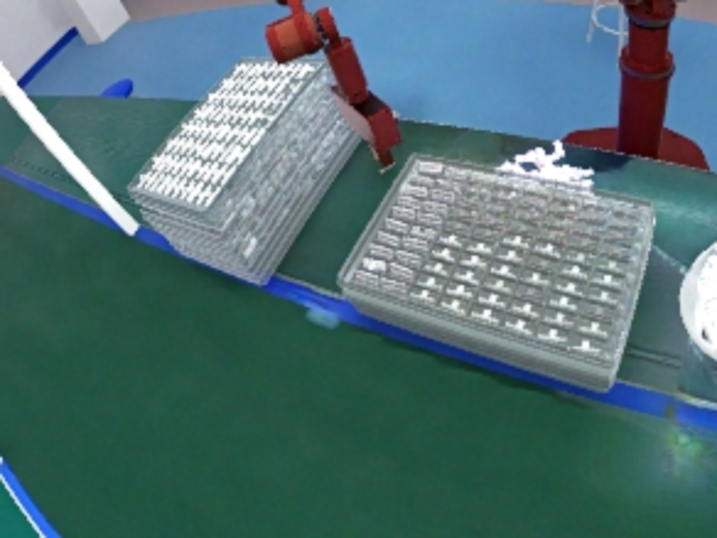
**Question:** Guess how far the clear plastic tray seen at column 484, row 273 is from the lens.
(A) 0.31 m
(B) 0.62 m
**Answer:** (B) 0.62 m

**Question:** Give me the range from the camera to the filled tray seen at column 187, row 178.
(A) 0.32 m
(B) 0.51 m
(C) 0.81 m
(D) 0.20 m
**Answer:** (C) 0.81 m

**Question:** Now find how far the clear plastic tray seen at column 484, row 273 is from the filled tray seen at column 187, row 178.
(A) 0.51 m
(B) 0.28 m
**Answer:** (A) 0.51 m

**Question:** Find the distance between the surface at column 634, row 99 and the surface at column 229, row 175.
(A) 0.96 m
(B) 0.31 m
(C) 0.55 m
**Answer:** (A) 0.96 m

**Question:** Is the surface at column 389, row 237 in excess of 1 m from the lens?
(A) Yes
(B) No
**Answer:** (B) No

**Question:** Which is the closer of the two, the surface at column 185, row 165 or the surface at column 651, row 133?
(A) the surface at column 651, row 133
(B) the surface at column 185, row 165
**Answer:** (B) the surface at column 185, row 165

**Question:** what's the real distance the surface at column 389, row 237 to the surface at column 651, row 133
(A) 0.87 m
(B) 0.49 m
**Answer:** (A) 0.87 m

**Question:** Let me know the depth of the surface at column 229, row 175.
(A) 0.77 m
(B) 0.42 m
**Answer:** (A) 0.77 m

